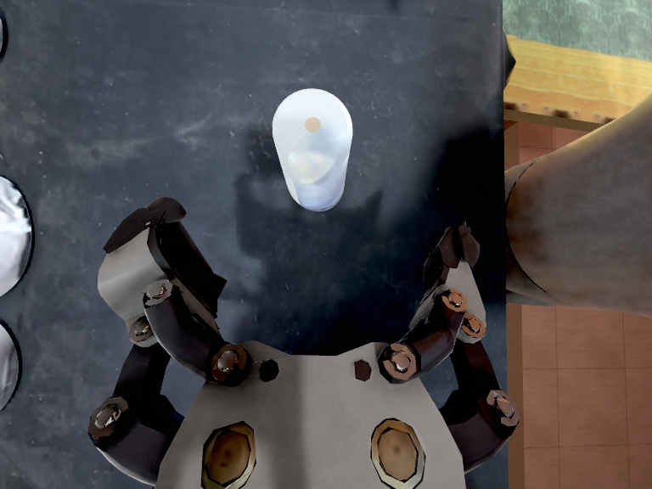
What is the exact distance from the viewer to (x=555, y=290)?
11.24 inches

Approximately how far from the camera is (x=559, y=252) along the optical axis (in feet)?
0.808

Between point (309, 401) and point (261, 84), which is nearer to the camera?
point (309, 401)

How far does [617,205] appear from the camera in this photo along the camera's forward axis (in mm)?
193

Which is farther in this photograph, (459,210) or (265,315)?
(459,210)

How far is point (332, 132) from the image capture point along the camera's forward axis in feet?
0.535

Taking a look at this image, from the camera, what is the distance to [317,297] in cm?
23.5

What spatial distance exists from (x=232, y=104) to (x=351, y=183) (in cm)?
15.0

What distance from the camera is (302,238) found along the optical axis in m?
0.237

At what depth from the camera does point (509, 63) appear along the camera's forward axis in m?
0.264

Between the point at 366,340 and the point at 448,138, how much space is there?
23.9cm

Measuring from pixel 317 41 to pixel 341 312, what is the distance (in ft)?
0.967

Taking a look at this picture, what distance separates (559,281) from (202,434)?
373mm

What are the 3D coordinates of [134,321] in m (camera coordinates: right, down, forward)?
(-0.066, 0.026, 0.078)

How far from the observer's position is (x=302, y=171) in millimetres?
170

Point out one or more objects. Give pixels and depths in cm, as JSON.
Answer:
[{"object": "white cylinder", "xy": [307, 116], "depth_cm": 16.3}]

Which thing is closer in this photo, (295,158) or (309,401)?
(309,401)

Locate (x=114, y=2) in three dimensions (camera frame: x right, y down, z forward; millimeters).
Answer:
(-219, -250, 235)
